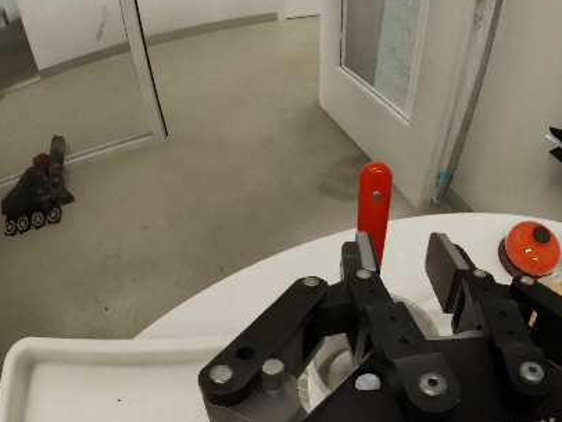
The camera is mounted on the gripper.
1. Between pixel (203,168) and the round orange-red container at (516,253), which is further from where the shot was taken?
pixel (203,168)
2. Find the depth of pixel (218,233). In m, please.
1.4 meters
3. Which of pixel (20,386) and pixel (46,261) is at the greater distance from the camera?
pixel (46,261)
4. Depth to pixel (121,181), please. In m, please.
1.6 meters
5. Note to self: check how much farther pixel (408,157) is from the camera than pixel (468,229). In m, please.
0.9 meters
